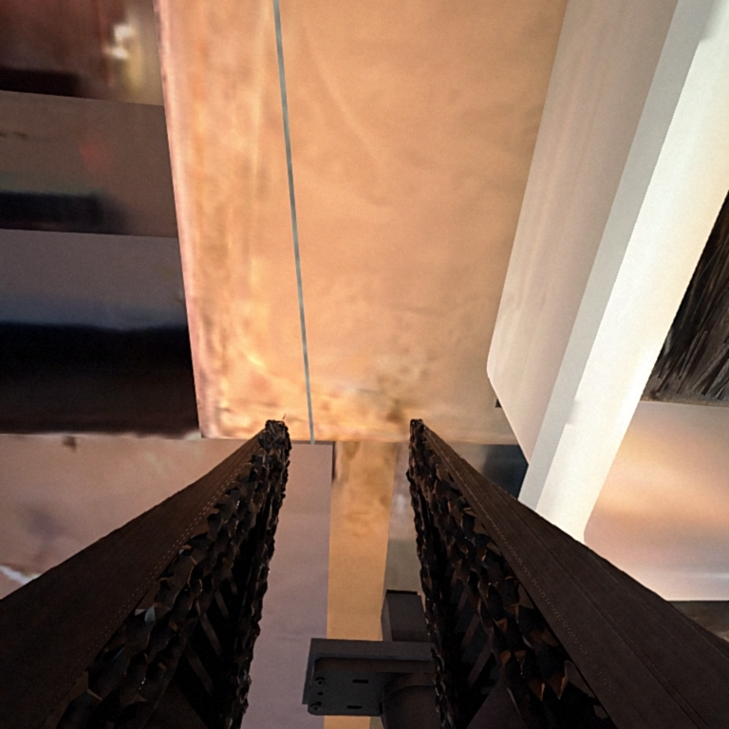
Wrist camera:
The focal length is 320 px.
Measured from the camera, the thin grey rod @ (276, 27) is 152 millimeters away.
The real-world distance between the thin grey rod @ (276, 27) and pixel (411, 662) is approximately 475 millimeters.
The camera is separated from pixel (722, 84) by 62 millimeters.
